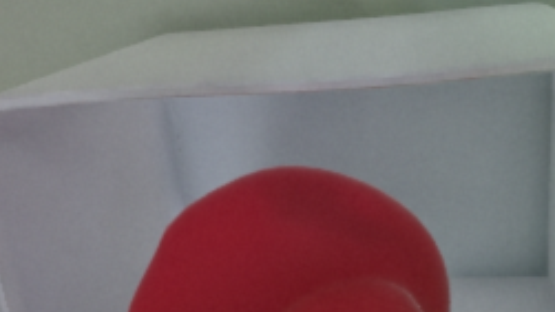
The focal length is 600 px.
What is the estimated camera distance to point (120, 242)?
0.479 feet

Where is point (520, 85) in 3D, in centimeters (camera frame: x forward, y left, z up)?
(15.3, -6.4, 1.9)

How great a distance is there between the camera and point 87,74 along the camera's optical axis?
0.359ft

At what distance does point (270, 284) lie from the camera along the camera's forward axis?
0.086 meters

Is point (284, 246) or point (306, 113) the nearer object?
point (284, 246)

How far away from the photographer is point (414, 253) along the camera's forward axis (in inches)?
3.52

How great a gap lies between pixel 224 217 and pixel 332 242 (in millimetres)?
17

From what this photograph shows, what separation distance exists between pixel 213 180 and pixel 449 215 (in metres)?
0.069

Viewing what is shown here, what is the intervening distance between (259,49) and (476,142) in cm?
7.5

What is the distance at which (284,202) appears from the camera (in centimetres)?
8.8

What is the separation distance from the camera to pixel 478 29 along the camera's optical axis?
0.361ft

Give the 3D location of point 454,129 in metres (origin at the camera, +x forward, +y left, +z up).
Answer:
(0.160, -0.048, 0.007)

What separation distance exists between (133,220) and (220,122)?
0.037 m

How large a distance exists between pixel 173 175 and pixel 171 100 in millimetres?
22

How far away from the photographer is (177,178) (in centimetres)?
17.8

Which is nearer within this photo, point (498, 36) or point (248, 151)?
point (498, 36)

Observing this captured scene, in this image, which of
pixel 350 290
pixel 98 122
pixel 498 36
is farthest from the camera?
pixel 98 122

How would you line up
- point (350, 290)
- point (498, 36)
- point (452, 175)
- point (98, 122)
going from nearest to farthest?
1. point (350, 290)
2. point (498, 36)
3. point (98, 122)
4. point (452, 175)

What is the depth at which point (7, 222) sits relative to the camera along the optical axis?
109mm

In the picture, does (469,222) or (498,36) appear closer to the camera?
(498,36)

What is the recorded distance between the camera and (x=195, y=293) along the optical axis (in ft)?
0.293

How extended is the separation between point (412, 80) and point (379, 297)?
0.106 ft

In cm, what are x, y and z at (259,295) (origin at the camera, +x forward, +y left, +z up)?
(8.6, 0.2, -2.0)
